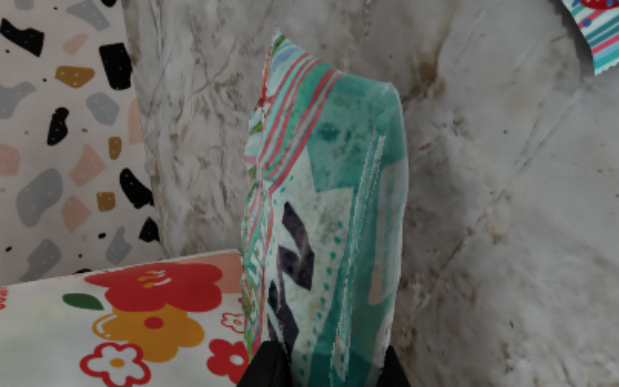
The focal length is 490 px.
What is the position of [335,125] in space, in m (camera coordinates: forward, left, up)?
(0.084, -0.005, 0.012)

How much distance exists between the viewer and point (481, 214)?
25.8 cm

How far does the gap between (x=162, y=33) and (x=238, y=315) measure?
0.312 metres

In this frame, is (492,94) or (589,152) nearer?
(589,152)

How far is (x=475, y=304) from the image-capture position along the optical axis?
268 mm

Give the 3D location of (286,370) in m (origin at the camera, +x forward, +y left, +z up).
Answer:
(0.095, 0.004, -0.033)

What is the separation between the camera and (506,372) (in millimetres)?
260

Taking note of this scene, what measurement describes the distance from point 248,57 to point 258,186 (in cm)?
29.3

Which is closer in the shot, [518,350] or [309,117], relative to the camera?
[309,117]

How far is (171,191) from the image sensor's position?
0.512 meters

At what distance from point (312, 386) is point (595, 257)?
0.612 ft

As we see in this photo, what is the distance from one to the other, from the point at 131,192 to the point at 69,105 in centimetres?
11.7

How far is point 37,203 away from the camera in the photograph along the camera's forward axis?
1.668ft

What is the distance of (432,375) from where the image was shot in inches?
11.63

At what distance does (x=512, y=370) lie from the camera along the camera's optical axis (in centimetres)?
25.7

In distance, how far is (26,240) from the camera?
49.9cm
